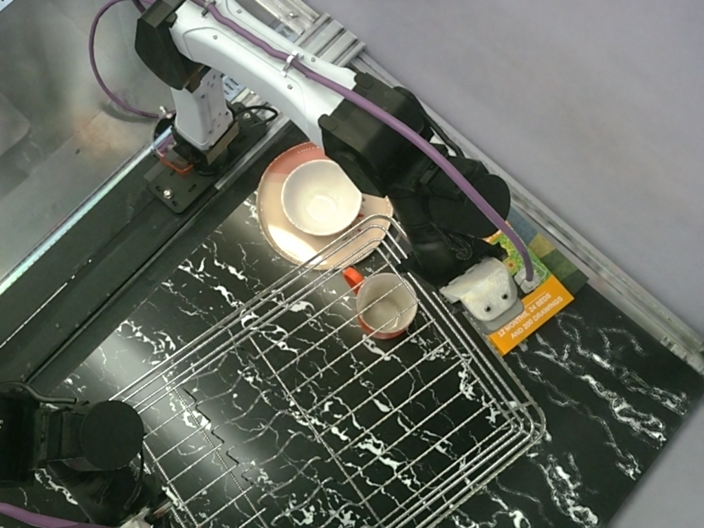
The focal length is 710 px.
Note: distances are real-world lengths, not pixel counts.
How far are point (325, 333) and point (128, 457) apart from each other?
47.9cm

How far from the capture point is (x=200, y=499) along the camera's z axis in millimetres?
982

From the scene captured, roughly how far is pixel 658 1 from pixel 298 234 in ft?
1.919

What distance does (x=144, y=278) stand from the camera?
1.073 meters

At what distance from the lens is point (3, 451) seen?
0.594 metres

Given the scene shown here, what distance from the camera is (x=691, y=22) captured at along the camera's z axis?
672 mm

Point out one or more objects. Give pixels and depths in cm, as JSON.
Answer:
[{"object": "white bowl", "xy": [330, 189], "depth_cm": 108.9}, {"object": "silver wire dish rack", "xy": [501, 459], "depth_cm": 77.7}]

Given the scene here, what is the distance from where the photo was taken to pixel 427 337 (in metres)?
1.049

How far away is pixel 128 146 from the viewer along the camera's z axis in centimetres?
111.4

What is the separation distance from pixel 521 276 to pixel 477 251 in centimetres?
8.6

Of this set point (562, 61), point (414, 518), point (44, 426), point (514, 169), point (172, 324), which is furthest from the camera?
point (514, 169)

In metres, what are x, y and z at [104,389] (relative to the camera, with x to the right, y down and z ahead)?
(-0.353, 0.179, 1.019)

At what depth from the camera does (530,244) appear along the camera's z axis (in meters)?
1.053

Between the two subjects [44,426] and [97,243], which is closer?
[44,426]

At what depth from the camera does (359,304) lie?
39.77 inches

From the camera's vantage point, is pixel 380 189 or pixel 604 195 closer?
pixel 380 189

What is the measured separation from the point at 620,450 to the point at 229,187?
0.698 m

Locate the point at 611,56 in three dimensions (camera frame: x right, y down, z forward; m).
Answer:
(0.285, -0.228, 0.784)
